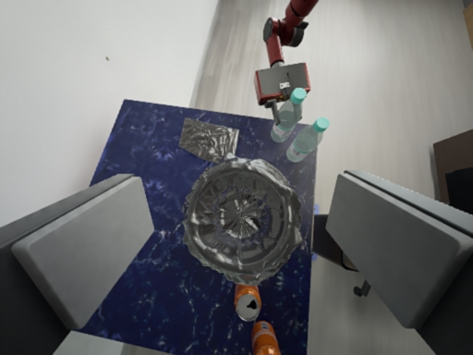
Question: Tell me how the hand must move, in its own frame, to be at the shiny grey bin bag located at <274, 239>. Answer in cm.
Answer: right by 7.0 / down by 18.0 / forward by 17.2

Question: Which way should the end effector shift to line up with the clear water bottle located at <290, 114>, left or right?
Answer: right

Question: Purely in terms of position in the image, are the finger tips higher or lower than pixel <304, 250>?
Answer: higher

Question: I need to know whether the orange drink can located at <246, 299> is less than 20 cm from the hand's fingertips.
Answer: no

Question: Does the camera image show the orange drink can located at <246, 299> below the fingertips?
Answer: yes

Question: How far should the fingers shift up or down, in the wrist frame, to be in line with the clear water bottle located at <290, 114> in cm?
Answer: up by 4.2

